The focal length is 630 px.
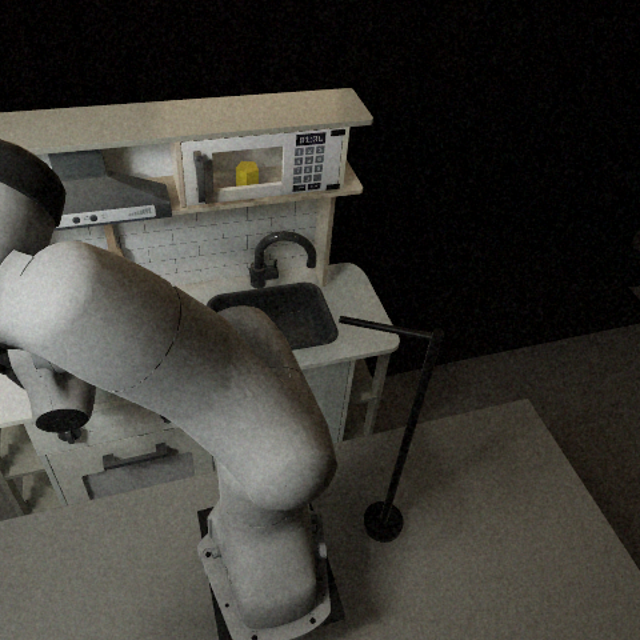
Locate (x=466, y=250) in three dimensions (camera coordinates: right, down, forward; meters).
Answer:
(0.548, -0.263, 2.346)

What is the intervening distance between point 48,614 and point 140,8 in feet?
4.633

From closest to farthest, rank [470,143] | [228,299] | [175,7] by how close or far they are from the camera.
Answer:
1. [228,299]
2. [175,7]
3. [470,143]

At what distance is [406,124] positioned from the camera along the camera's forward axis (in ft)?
6.874

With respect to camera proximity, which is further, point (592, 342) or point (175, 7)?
point (592, 342)

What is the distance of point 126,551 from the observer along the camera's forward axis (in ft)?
3.439

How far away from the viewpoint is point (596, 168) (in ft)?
7.244

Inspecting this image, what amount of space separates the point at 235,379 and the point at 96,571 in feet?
2.031

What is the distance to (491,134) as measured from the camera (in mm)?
2125

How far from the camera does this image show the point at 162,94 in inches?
69.90

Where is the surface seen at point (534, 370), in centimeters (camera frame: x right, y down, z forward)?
(67.0, 15.6, 196.2)

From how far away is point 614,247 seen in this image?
2.353 m

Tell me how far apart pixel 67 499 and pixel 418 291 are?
130.4 centimetres

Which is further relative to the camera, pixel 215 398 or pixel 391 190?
pixel 391 190

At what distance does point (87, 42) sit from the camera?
1650 mm

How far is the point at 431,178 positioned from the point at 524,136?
1.123 ft

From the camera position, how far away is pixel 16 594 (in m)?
0.992

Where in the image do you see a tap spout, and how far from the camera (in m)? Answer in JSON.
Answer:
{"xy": [288, 238], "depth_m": 1.243}
